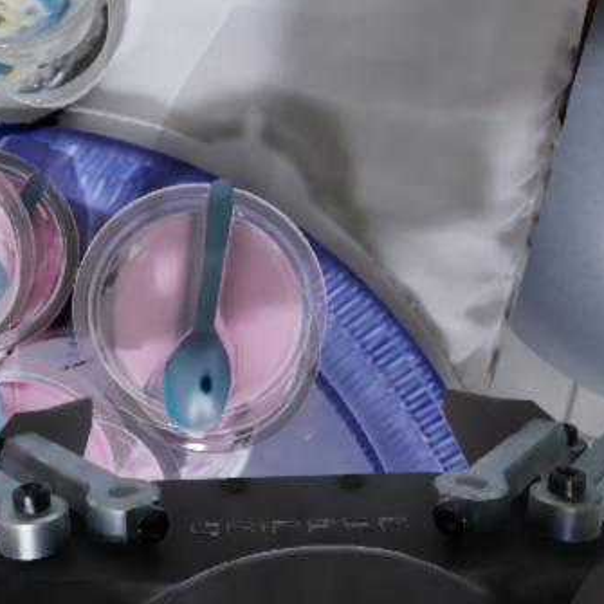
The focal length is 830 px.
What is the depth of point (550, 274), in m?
0.597
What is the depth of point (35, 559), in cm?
11.5
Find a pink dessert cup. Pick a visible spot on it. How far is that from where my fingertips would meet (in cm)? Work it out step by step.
Where the fingertips would meet: pixel (266, 392), depth ~ 23.6 cm
Pink dessert cup: pixel (217, 338), depth ~ 25.7 cm
Forward = object depth - fingertip depth = 25.7 - 23.6 = 2.1 cm
Right of the fingertips ~ -1.5 cm
Down from the fingertips ~ -1.5 cm
Distance = sqrt(forward**2 + right**2 + down**2) = sqrt(2.1**2 + (-1.5)**2 + (-1.5)**2) = 3.0 cm
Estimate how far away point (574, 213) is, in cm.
56.9
